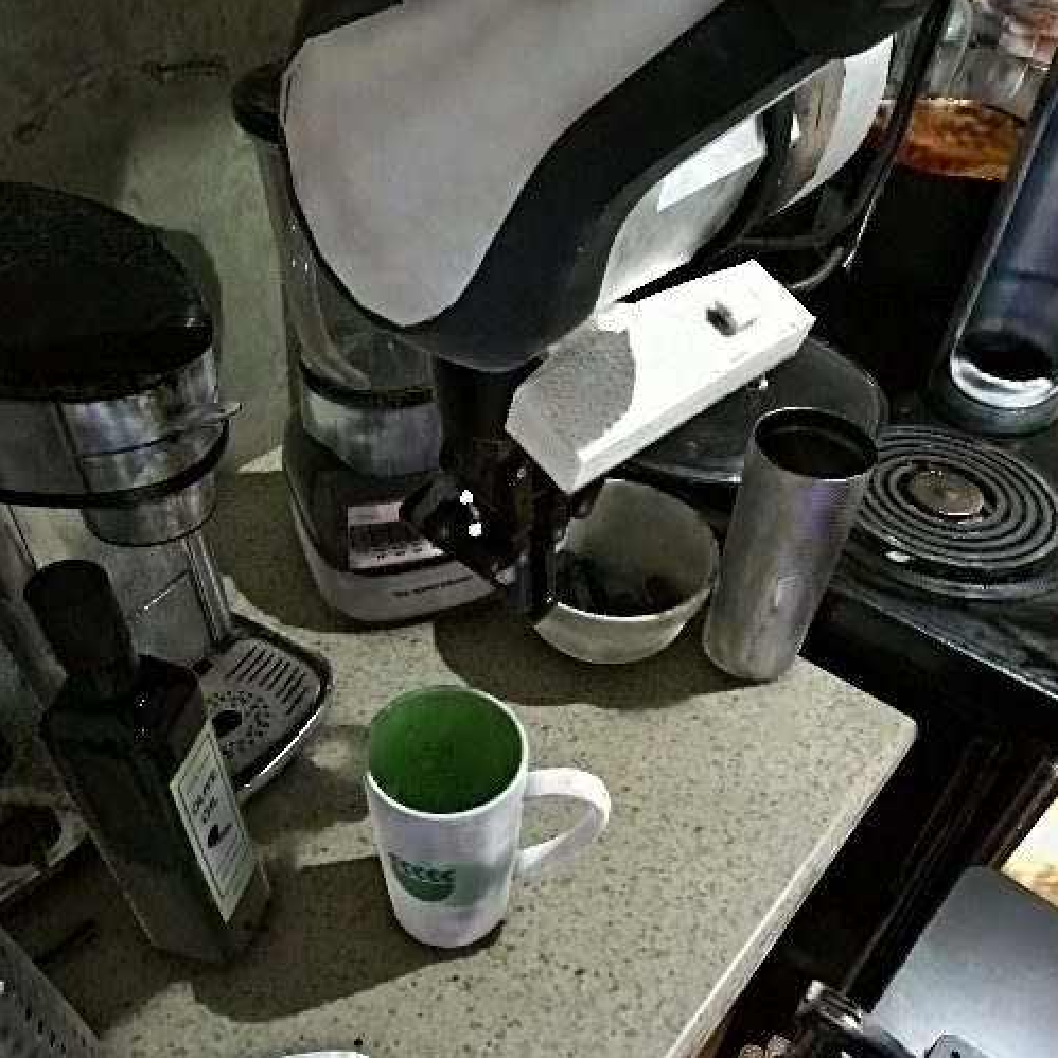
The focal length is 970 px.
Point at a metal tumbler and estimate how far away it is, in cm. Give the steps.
Location: (757, 588)
Endpoints: (737, 676), (826, 409)
Size in pixels = sqrt((826 - 737)**2 + (676 - 409)**2) = 281 px
Real size ~ 19.9 cm
Distance from the camera = focal length * real size / size in pixels = 970 * 19.9 / 281 = 68.7 cm
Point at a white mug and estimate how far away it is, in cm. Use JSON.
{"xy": [444, 887], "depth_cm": 50.7}
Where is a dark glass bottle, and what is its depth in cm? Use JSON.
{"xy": [153, 711], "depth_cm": 42.2}
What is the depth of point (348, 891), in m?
0.596
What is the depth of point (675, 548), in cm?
75.6
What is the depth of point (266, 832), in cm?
62.2
